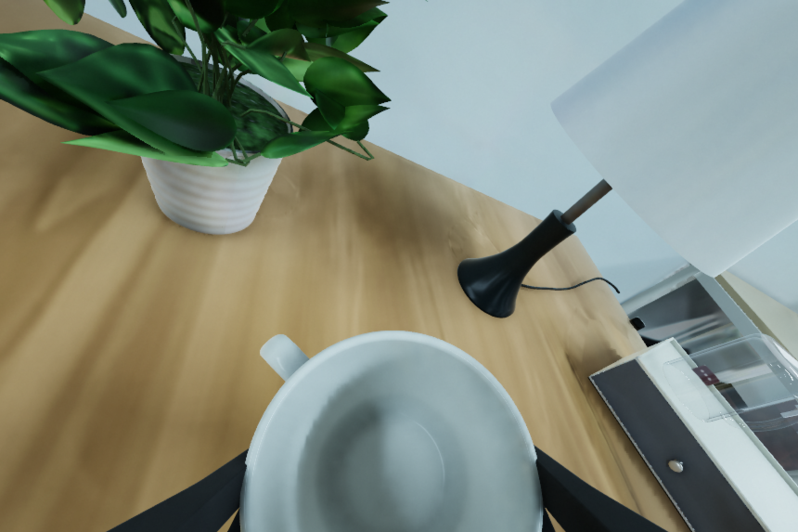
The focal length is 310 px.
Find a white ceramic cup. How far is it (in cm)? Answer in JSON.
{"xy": [397, 450], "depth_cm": 14.9}
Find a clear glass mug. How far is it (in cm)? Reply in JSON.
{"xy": [738, 378], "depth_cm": 32.3}
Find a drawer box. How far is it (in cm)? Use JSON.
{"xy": [747, 499], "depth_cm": 31.1}
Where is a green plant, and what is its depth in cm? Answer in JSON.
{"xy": [145, 102], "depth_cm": 14.7}
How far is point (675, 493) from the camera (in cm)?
35.4
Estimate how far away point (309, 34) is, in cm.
20.3
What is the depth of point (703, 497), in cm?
33.5
